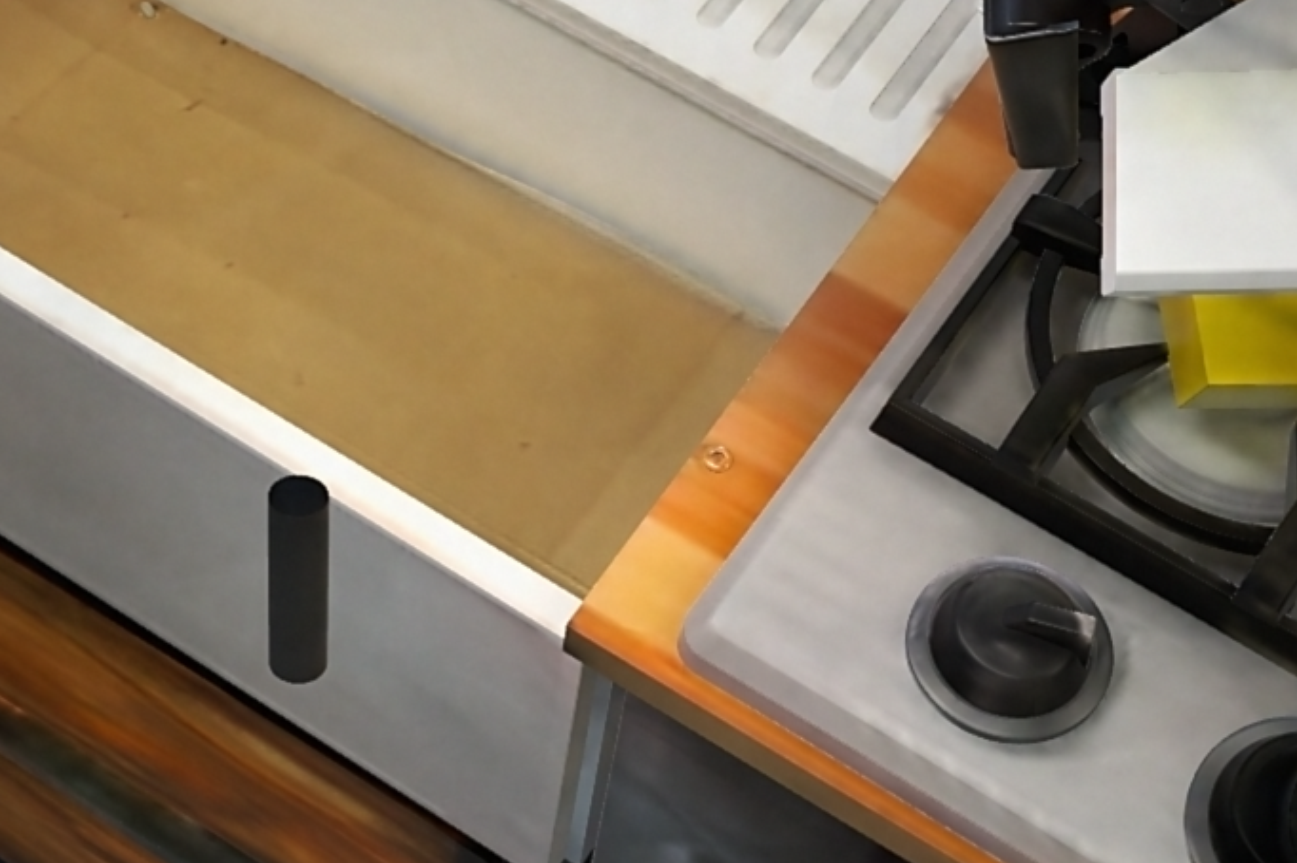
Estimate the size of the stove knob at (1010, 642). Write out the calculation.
True span ≈ 3.9 cm
Edge pixels: (950, 585), (1071, 699)
Apparent span = √((1071 - 950)² + (699 - 585)²) = 166 px
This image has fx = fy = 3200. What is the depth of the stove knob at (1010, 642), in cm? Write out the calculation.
Distance = focal length · true span / apparent span = 3200 · 3.9 / 166 = 75.2 cm
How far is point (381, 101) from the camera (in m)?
0.981
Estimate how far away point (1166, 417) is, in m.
0.789
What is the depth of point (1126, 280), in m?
0.526
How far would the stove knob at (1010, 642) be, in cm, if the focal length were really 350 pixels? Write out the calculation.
Distance = focal length · true span / apparent span = 350 · 3.9 / 166 = 8.2 cm
